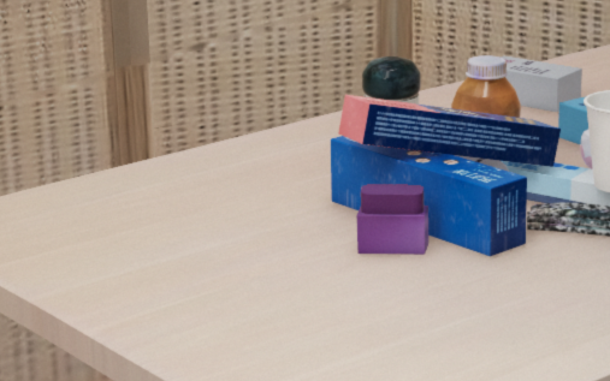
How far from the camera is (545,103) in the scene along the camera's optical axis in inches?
76.51

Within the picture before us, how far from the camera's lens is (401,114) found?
5.069 feet

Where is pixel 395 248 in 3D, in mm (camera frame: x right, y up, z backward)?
(82, -53, -1511)

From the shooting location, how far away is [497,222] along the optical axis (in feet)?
4.903

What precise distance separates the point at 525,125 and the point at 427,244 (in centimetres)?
16.7

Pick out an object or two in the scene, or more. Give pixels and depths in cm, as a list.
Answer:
- purple toy block (379, 218): 150.3 cm

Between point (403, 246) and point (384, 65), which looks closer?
point (403, 246)

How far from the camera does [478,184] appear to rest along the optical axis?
1.490 metres

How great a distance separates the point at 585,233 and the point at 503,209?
10.1cm

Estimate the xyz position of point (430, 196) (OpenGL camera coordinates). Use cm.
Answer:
(11.6, -0.6, -154.1)

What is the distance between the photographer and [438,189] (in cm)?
153.0

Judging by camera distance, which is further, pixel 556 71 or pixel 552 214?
pixel 556 71

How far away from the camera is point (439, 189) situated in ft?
5.015

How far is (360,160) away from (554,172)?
0.634 ft

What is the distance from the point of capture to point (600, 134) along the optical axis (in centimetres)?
155.0

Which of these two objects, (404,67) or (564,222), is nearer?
(564,222)

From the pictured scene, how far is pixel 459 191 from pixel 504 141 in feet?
0.365

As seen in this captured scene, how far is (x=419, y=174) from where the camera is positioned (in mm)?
1545
